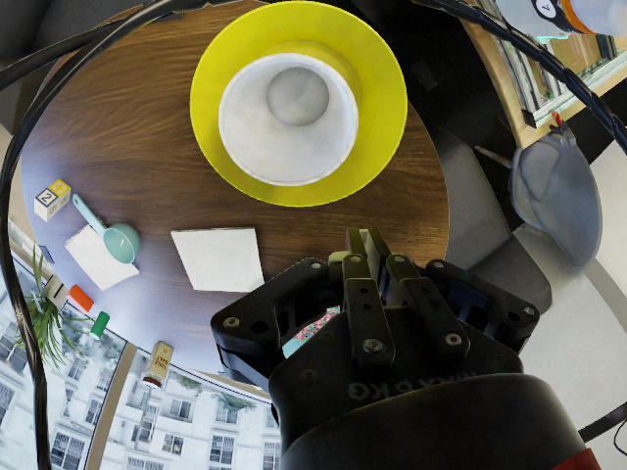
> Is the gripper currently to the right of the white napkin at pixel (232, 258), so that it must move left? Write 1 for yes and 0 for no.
1
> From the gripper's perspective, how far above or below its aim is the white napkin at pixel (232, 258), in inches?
down by 4.4 inches
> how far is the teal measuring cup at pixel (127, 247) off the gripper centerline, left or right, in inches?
left by 12.3 inches
